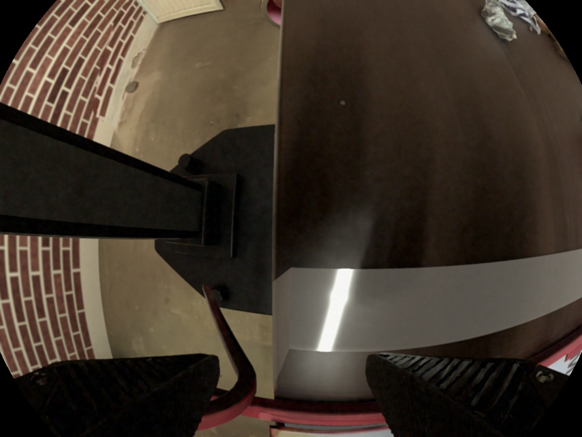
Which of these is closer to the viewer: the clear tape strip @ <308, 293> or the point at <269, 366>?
The clear tape strip @ <308, 293> is closest.
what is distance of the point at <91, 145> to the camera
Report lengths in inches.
That's 8.6 in.
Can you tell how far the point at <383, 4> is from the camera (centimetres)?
Close to 11.9 cm.
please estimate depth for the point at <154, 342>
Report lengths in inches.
Its depth is about 38.5 in.
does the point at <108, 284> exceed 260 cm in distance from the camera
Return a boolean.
false
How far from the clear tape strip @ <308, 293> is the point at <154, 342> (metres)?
The distance is about 1.370 m.
